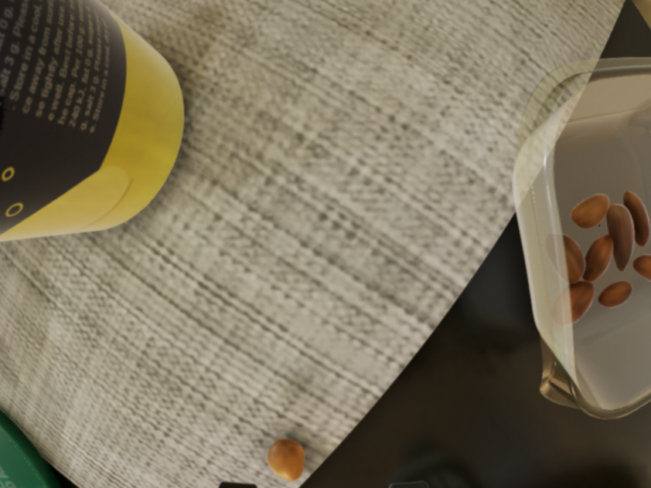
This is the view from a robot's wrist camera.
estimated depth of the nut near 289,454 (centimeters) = 9.7
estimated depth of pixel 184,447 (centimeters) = 10.6
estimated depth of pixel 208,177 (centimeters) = 9.9
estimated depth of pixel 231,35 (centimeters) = 9.5
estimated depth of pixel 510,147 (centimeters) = 9.7
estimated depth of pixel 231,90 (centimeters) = 9.7
